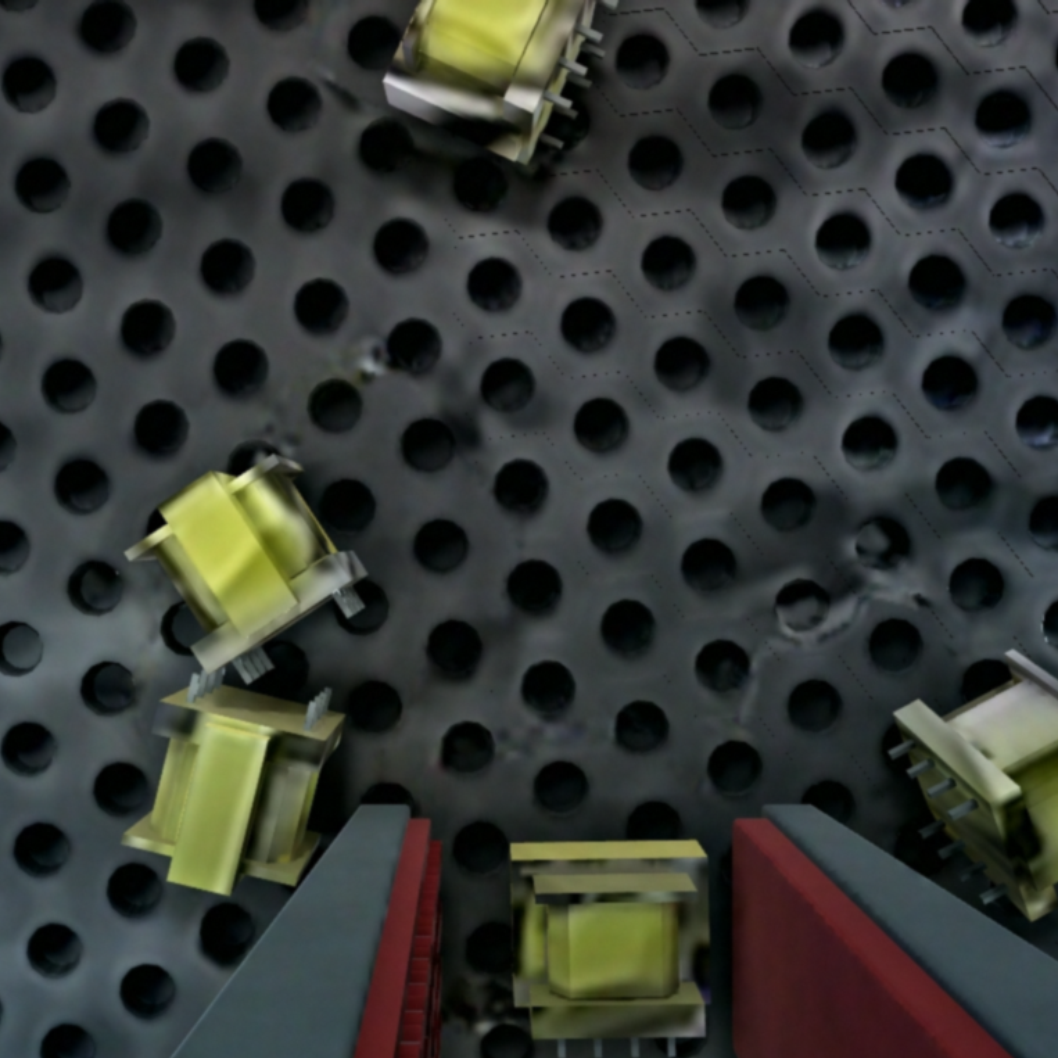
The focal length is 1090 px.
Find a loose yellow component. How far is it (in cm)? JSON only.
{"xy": [630, 974], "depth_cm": 9.4}
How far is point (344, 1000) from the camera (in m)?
0.058
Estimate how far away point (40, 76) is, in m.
0.110
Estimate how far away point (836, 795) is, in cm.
10.9
